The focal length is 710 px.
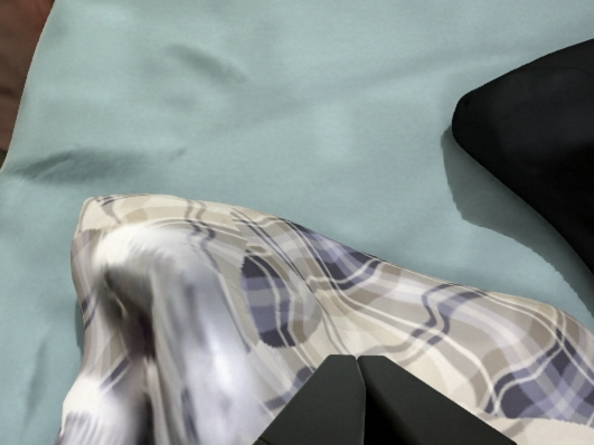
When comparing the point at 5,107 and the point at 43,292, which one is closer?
the point at 43,292

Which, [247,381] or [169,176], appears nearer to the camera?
[247,381]

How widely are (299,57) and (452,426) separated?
1.176ft

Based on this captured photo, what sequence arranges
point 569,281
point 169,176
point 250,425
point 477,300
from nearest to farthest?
point 250,425
point 477,300
point 569,281
point 169,176

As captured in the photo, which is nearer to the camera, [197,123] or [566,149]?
[566,149]

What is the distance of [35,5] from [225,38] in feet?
2.365

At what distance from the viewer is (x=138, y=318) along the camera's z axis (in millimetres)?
229

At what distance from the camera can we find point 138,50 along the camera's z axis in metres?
0.404

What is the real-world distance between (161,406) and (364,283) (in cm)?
12.5

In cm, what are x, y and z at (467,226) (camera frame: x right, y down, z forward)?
(8.5, 0.2, 36.0)

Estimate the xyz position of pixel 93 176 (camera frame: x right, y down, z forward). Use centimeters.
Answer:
(-10.4, -2.4, 35.7)

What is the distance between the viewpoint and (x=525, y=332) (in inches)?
11.25

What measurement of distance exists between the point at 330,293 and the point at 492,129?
108 mm

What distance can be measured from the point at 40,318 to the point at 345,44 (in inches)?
9.15

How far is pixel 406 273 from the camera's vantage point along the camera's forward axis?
12.41 inches

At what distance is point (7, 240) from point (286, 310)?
0.165m

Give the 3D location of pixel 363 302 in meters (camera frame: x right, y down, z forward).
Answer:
(0.028, 0.034, 0.299)

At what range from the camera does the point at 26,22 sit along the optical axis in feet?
3.414

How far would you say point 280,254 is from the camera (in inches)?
10.42

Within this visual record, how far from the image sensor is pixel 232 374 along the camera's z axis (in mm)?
192

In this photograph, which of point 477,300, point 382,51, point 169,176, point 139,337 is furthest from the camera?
point 382,51

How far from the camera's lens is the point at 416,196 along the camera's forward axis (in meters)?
0.368

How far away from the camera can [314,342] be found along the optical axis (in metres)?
0.240
